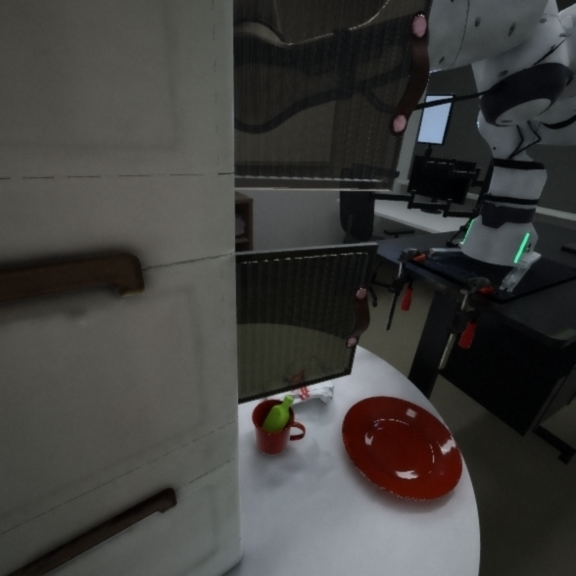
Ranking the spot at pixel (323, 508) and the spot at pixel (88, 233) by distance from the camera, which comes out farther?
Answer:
The spot at pixel (323, 508)
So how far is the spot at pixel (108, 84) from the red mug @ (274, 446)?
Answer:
0.661m
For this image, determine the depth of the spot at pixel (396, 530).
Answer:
0.559m
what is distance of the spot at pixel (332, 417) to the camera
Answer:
0.780m
